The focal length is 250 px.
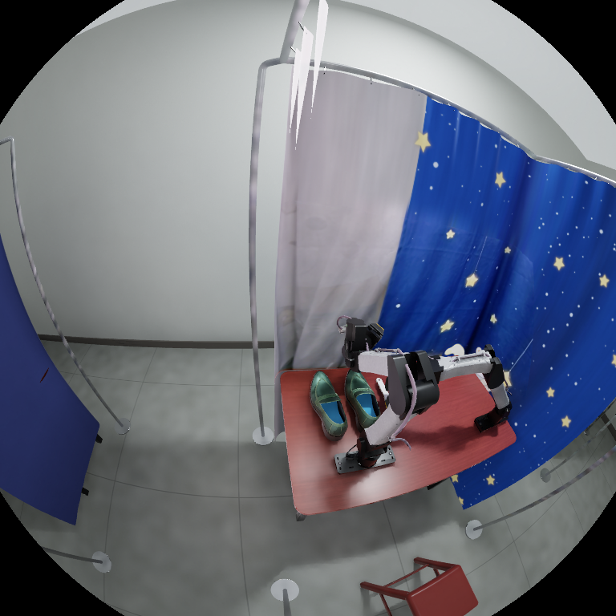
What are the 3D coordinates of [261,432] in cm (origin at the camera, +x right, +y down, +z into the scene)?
(-28.8, 77.9, 139.1)

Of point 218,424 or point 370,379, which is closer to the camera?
point 370,379

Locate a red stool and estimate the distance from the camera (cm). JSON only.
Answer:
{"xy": [423, 561], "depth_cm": 67.0}

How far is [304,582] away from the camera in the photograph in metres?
0.679

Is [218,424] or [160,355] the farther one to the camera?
[160,355]

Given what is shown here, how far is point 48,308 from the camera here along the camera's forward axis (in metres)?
0.692

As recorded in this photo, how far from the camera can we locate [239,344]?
206.9 centimetres

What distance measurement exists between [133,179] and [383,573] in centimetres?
276.8

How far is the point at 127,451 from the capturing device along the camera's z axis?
1.126 metres

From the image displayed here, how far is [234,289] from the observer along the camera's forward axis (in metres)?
1.777

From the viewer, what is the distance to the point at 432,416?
83.4cm

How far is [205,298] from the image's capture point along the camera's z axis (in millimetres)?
1782

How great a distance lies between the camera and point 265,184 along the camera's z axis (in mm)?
1391

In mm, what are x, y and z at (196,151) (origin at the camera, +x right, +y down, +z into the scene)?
(-682, -956, 1188)

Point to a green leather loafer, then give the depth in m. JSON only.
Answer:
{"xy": [319, 388], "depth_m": 0.878}

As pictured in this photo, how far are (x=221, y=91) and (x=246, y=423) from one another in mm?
2123

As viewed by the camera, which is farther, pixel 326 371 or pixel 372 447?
pixel 326 371

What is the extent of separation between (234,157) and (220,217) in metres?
0.403

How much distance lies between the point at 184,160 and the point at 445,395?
1.903 metres
